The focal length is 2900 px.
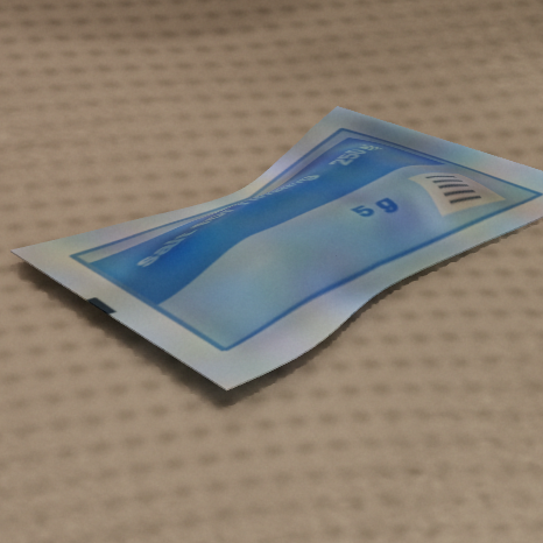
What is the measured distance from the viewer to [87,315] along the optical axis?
0.732 m

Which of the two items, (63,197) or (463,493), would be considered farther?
(63,197)

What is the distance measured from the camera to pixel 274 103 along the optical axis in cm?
83.2

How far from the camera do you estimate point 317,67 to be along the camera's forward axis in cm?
85.2

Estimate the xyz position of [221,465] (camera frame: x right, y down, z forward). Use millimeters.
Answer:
(-12, 45, 674)

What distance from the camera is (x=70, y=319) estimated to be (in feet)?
2.395

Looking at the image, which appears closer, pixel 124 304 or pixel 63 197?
pixel 124 304

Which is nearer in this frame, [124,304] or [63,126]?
[124,304]

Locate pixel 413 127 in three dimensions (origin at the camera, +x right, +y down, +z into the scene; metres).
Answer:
(0.040, -0.041, 0.819)

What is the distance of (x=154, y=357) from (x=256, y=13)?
0.647 ft

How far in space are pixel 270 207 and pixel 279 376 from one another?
0.215 ft

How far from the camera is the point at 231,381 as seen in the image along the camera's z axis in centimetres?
69.3

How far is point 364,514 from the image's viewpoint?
0.658m

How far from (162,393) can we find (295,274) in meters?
0.052

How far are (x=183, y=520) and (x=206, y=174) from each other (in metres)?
0.163

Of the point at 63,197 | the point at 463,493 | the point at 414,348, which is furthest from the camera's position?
the point at 63,197

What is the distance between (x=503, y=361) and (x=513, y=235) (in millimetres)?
62

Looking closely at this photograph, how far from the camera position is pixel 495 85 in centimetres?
84.2

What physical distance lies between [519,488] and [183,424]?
0.082m

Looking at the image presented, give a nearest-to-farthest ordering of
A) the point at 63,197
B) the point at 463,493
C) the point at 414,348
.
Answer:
the point at 463,493 < the point at 414,348 < the point at 63,197

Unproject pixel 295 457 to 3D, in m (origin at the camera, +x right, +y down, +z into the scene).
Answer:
(0.006, 0.043, 0.677)

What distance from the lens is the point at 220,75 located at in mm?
847

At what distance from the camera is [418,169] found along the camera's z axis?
2.561 feet
